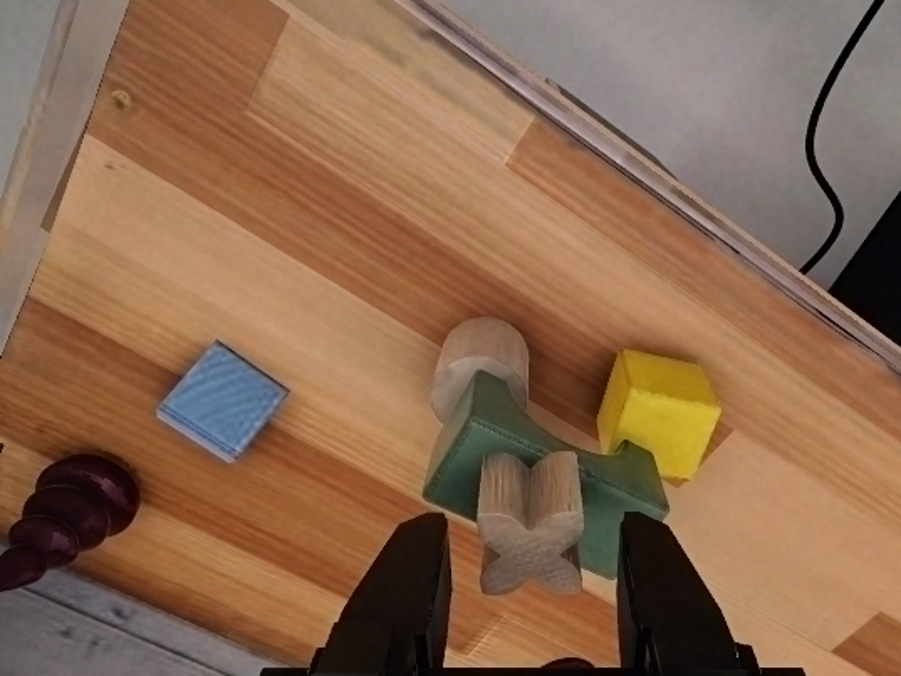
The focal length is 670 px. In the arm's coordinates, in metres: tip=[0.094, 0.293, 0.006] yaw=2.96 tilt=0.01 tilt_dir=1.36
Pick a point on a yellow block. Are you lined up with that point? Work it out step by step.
Yellow block: pixel (677, 405)
Where the gripper would land: (534, 494)
Gap right in the picture ~ 0.043 m
Gap up in the picture ~ 0.011 m
Picture right, in the arm's axes = (cos(yaw), sin(yaw)) = (cos(2.96), sin(2.96)) = (-0.984, 0.181)
Picture up, in the arm's axes = (-sin(yaw), cos(yaw)) = (-0.181, -0.984)
Move = gap right * picture right + gap up * picture up = 0.043 * (-0.984, 0.181) + 0.011 * (-0.181, -0.984) = (-0.044, -0.003) m
New position = tip + move = (0.094, 0.293) + (-0.044, -0.003) = (0.050, 0.290) m
Distance to move = sqrt((-0.044)**2 + (-0.003)**2) = 0.044 m
Lined up (within 0.02 m)? 0.044 >= 0.02, so no
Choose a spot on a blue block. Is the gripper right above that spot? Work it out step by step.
Blue block: pixel (222, 388)
Where the gripper would land: (534, 494)
Gap right in the picture ~ -0.102 m
Gap up in the picture ~ 0.005 m
Picture right, in the arm's axes = (cos(yaw), sin(yaw)) = (cos(2.96), sin(2.96)) = (-0.984, 0.181)
Picture up, in the arm's axes = (-sin(yaw), cos(yaw)) = (-0.181, -0.984)
Move = gap right * picture right + gap up * picture up = -0.102 * (-0.984, 0.181) + 0.005 * (-0.181, -0.984) = (0.099, -0.023) m
New position = tip + move = (0.094, 0.293) + (0.099, -0.023) = (0.193, 0.270) m
Distance to move = sqrt(0.099**2 + (-0.023)**2) = 0.102 m
Lined up (within 0.02 m)? 0.102 >= 0.02, so no
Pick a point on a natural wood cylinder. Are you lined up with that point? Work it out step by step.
Natural wood cylinder: pixel (468, 348)
Where the gripper would land: (534, 494)
Gap right in the picture ~ -0.019 m
Gap up in the picture ~ 0.027 m
Picture right, in the arm's axes = (cos(yaw), sin(yaw)) = (cos(2.96), sin(2.96)) = (-0.984, 0.181)
Picture up, in the arm's axes = (-sin(yaw), cos(yaw)) = (-0.181, -0.984)
Move = gap right * picture right + gap up * picture up = -0.019 * (-0.984, 0.181) + 0.027 * (-0.181, -0.984) = (0.014, -0.030) m
New position = tip + move = (0.094, 0.293) + (0.014, -0.030) = (0.108, 0.263) m
Distance to move = sqrt(0.014**2 + (-0.030)**2) = 0.033 m
Lined up (within 0.02 m)? 0.033 >= 0.02, so no
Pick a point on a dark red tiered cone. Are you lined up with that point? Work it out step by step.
Dark red tiered cone: pixel (96, 497)
Where the gripper would land: (534, 494)
Gap right in the picture ~ -0.150 m
Gap up in the picture ~ -0.035 m
Picture right, in the arm's axes = (cos(yaw), sin(yaw)) = (cos(2.96), sin(2.96)) = (-0.984, 0.181)
Picture up, in the arm's axes = (-sin(yaw), cos(yaw)) = (-0.181, -0.984)
Move = gap right * picture right + gap up * picture up = -0.150 * (-0.984, 0.181) + (-0.035) * (-0.181, -0.984) = (0.154, 0.007) m
New position = tip + move = (0.094, 0.293) + (0.154, 0.007) = (0.248, 0.300) m
Distance to move = sqrt(0.154**2 + 0.007**2) = 0.154 m
Lined up (within 0.02 m)? 0.154 >= 0.02, so no
